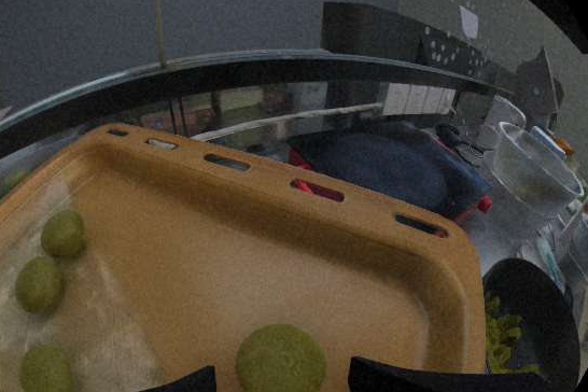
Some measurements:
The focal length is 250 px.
How far must the jaws travel forward to reach the level of the surface at (234,329)? A rough figure will do.
Answer:
1 inch in the pointing direction.
Should the hand be moved left or right to match up with the surface at (308,227)?
Answer:
From what I can see, right.
Compute the x-y correction (end-effector frame, no approach) needed to point the gripper at the surface at (234,329). A rough figure will do.
Answer:
The move is 1 inch left and 0 inches up.
How far apart sideways are the gripper tips and the surface at (11,304), and in what direction? A rough figure will do.
Answer:
7 inches left to line up with the surface at (11,304).
Estimate how much forward motion is left before the fingertips draw even with the surface at (308,227). A rough figure will do.
Answer:
About 2 inches.
